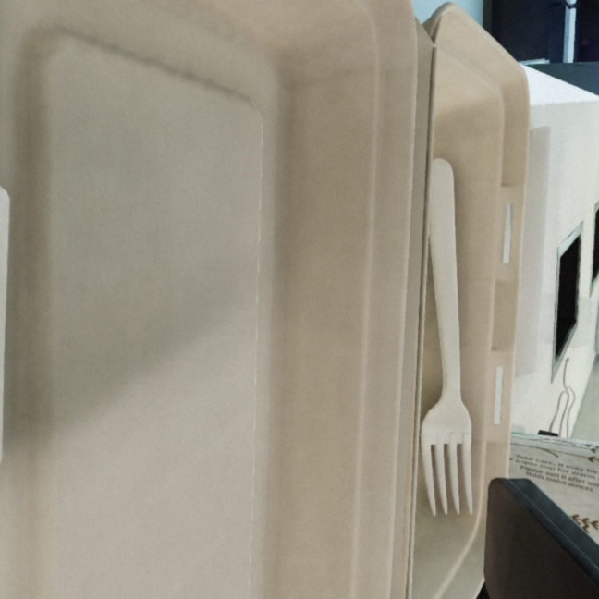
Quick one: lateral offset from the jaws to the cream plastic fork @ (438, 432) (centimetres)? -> right 10.3
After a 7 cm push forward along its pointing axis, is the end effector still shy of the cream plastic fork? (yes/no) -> yes
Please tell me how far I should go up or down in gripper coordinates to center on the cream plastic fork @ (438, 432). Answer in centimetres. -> down 6.2
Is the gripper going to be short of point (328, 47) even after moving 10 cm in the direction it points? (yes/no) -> no
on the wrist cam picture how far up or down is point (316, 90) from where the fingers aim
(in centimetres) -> up 8.6
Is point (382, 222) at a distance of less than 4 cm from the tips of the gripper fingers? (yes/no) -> no
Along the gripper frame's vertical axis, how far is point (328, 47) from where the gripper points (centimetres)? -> up 9.7
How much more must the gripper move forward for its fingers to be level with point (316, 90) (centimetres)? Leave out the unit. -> 5.6
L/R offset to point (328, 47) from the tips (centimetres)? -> right 2.5
